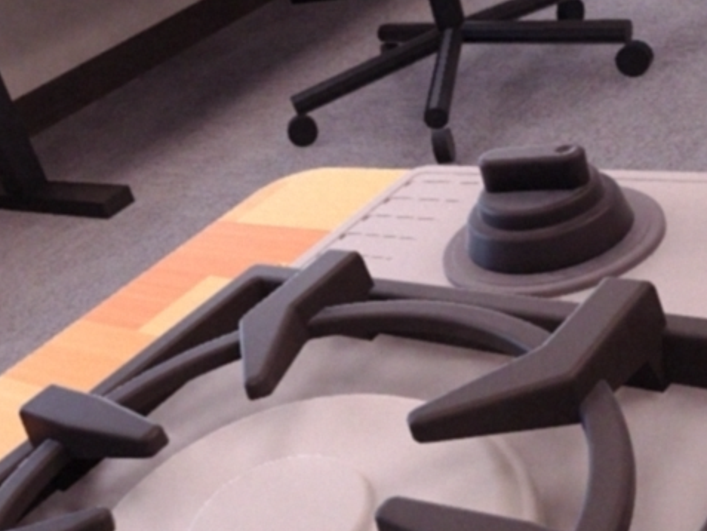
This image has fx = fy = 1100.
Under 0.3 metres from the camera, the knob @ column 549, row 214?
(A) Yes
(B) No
A
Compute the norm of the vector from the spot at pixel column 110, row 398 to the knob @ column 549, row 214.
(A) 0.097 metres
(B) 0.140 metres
A
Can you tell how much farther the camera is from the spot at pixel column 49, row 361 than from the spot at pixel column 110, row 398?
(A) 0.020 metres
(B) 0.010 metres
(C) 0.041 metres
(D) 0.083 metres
D
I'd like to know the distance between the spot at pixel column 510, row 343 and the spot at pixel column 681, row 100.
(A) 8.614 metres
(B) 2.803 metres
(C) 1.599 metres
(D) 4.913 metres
C
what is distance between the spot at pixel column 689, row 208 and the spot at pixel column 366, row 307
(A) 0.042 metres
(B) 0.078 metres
B
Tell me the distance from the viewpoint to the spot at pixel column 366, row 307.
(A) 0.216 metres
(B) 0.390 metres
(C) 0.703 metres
A
